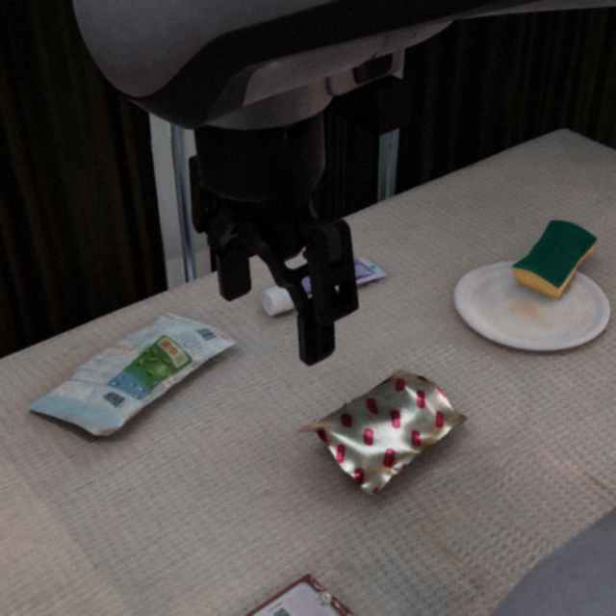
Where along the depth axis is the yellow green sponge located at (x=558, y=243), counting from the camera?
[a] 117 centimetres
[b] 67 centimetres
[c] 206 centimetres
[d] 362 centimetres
a
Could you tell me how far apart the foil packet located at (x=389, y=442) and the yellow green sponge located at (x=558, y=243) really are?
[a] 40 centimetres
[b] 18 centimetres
a
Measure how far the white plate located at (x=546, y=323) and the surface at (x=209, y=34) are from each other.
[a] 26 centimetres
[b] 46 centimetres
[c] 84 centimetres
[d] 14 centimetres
c
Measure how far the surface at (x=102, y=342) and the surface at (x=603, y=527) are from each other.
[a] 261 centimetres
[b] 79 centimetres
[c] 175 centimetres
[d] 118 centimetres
b
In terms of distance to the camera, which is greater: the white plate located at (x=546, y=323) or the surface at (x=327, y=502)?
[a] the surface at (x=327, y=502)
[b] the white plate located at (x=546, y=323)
b
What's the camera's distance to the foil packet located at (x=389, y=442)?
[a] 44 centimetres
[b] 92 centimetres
b
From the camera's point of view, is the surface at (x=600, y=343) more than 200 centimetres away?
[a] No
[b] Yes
a
